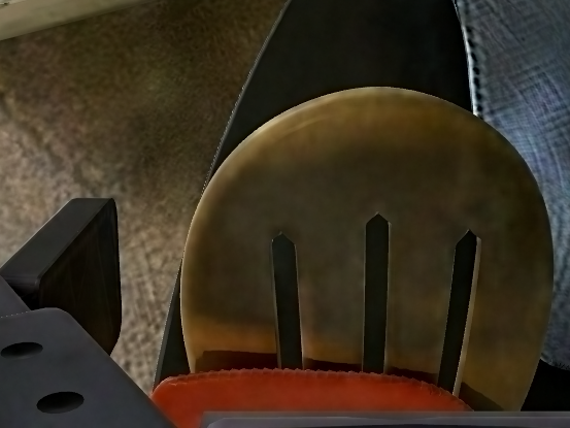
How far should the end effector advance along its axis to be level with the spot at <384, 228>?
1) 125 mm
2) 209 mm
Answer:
2
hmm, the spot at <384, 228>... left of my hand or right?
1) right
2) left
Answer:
1
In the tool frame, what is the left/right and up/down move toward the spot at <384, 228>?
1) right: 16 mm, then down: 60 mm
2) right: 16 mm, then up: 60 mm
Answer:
1
